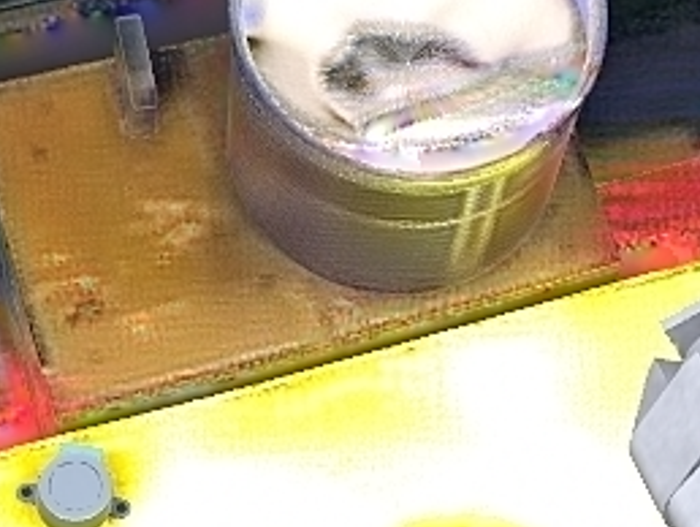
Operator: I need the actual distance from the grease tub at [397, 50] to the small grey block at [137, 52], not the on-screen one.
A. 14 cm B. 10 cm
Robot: B.
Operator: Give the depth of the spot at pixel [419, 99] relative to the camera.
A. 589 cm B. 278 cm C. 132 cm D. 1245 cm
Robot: C.
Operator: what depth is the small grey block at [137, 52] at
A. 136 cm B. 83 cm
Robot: A.
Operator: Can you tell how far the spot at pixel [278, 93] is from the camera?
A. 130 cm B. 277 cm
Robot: A.
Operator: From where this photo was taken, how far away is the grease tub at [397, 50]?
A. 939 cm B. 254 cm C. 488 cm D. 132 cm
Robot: D.
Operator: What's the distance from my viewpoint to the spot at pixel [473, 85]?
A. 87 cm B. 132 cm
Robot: B.
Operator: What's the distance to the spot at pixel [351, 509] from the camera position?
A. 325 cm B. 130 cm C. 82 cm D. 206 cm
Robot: B.
